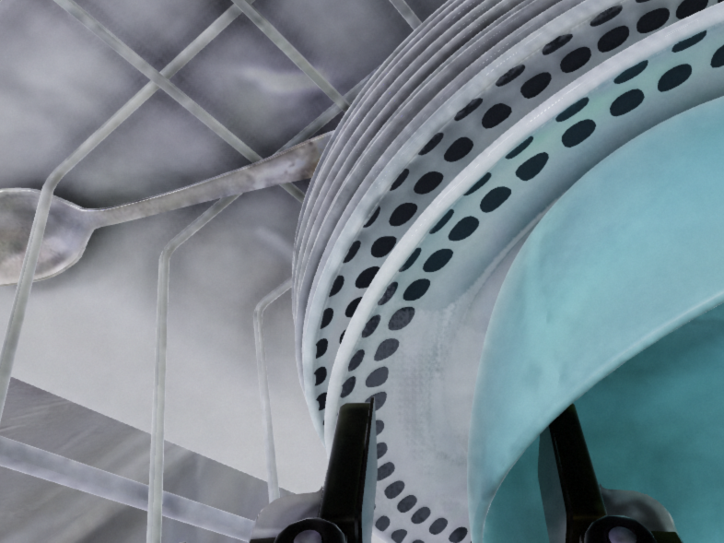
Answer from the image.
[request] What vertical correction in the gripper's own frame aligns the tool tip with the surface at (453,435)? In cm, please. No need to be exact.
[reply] You'd move 5 centimetres down.
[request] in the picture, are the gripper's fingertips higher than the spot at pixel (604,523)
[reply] Yes.
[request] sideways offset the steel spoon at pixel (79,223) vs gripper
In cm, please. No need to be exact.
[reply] It comes to 12 centimetres left.
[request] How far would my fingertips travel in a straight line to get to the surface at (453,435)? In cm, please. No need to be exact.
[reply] Estimated at 9 centimetres.
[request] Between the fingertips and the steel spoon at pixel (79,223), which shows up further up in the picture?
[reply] In the picture, the steel spoon at pixel (79,223) appears further up.
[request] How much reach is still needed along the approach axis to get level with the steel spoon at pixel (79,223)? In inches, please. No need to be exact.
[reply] Close to 4 inches.
